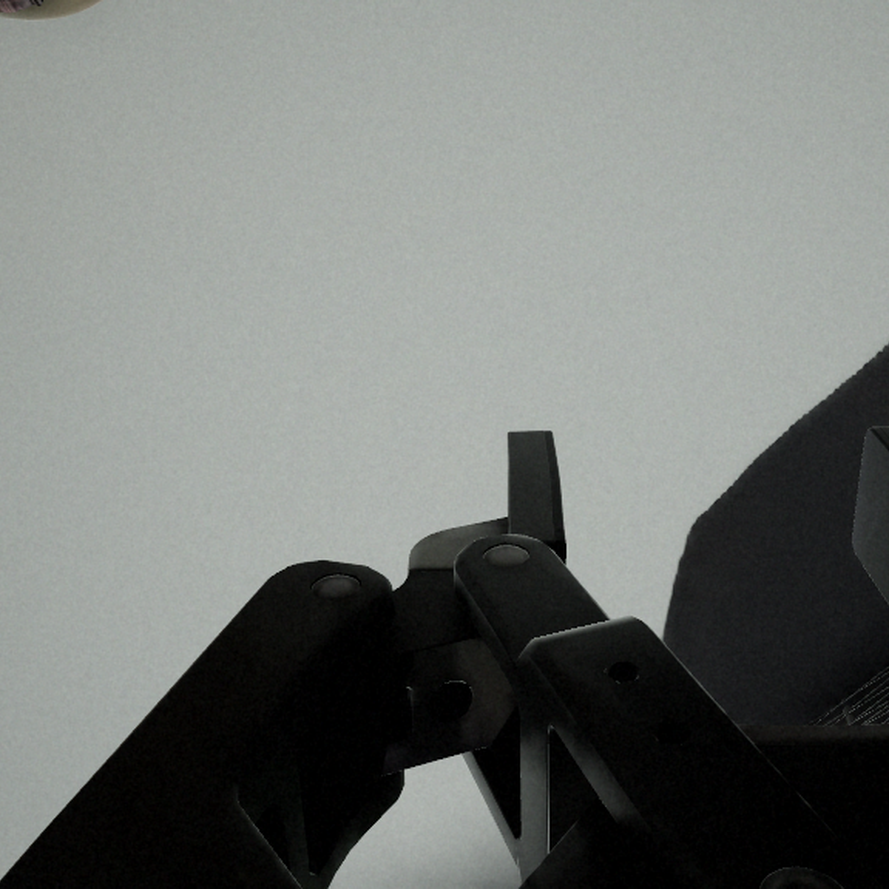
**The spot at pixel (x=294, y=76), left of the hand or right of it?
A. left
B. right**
A

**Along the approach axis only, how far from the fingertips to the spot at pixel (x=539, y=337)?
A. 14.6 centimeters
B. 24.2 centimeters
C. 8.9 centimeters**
A

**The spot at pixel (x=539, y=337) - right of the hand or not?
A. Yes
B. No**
B

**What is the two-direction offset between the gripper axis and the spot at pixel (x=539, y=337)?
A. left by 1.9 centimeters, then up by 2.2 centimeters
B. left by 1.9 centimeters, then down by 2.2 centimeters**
B

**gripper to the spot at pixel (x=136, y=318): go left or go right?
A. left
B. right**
A

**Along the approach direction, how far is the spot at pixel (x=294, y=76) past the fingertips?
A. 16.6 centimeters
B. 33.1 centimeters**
A

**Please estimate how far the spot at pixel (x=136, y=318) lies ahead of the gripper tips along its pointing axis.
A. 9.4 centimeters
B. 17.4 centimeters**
B

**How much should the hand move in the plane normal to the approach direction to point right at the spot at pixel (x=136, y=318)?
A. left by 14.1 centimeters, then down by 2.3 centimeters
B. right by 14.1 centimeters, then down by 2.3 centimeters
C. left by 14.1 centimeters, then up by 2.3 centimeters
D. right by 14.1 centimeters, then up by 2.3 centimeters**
A

